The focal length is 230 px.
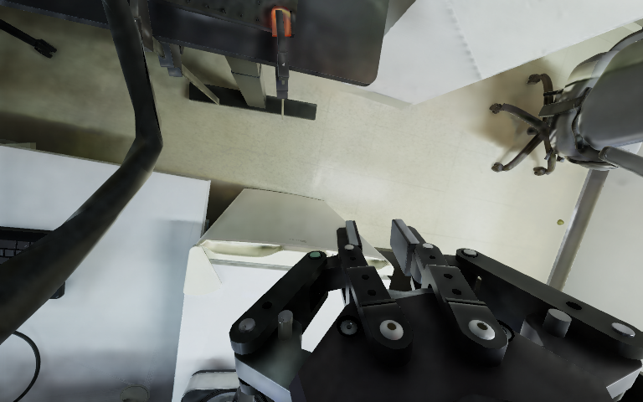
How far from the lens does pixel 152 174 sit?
21.70 inches

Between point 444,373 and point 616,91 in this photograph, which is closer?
point 444,373

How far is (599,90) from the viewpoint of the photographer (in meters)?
0.91

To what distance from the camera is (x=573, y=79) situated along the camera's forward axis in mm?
1053

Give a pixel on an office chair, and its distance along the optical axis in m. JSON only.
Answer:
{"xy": [588, 135], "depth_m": 0.921}

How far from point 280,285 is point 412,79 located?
1209 millimetres

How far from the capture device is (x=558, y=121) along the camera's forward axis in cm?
107.0

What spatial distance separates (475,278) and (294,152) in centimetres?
124.5

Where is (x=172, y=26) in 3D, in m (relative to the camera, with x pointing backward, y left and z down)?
(-0.360, 0.236, -0.277)

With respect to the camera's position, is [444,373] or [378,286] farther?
[378,286]

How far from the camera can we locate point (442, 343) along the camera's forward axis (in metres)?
0.07

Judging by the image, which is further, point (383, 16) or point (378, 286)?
point (383, 16)

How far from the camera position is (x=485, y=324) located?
6.4 cm

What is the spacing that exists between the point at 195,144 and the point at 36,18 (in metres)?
0.77

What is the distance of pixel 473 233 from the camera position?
1.66 m

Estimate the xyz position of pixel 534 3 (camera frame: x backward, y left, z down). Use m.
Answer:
(-0.536, -0.504, -0.466)

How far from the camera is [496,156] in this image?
5.152 ft

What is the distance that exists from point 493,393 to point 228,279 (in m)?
0.53
